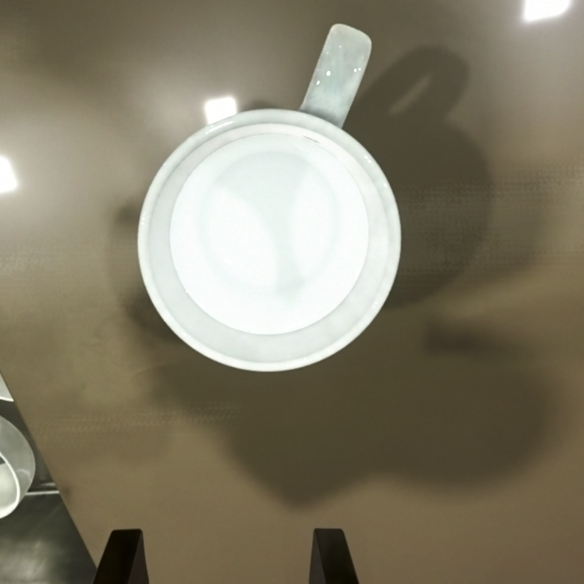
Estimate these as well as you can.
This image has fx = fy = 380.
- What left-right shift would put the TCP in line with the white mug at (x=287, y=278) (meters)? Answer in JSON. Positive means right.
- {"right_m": 0.023}
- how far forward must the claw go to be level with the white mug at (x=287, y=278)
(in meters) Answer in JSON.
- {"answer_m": 0.083}
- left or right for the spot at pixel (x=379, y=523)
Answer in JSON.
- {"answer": "right"}
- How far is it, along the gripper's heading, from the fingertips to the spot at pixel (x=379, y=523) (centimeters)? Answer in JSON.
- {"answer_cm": 14.0}
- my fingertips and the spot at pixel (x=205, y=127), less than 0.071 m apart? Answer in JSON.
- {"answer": false}
